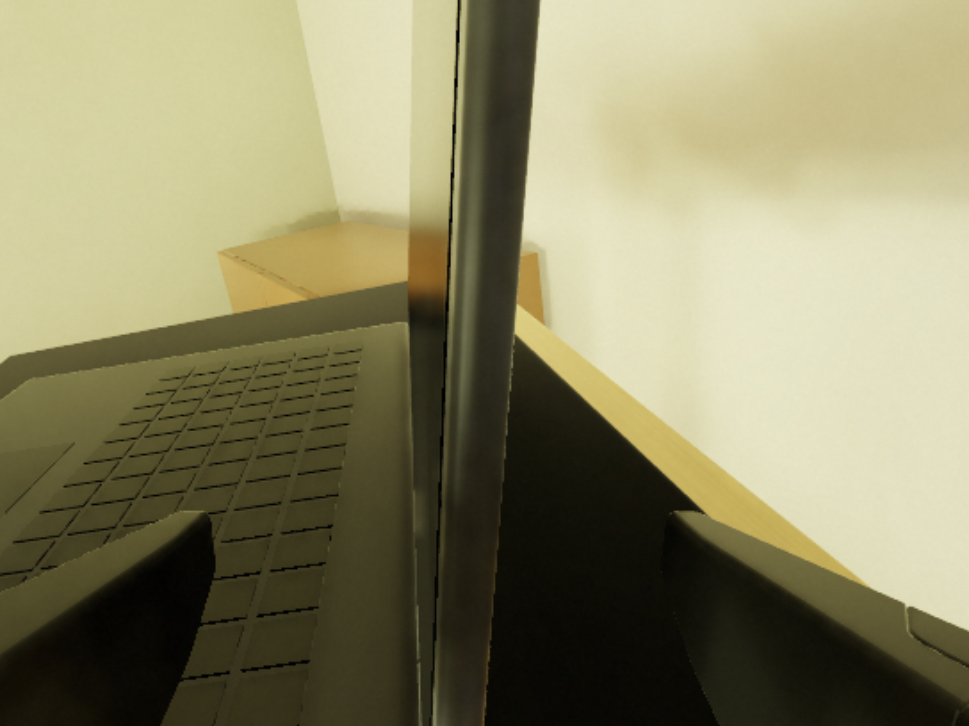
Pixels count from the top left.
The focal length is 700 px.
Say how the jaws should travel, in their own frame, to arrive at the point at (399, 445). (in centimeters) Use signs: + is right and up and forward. -1.2, -4.3, 14.6
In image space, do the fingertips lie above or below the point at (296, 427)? below
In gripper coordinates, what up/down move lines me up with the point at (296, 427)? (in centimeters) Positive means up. -4.7
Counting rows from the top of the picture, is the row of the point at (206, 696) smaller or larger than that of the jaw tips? larger
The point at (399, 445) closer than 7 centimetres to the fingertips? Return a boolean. false
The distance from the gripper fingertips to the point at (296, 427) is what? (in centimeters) 18.8
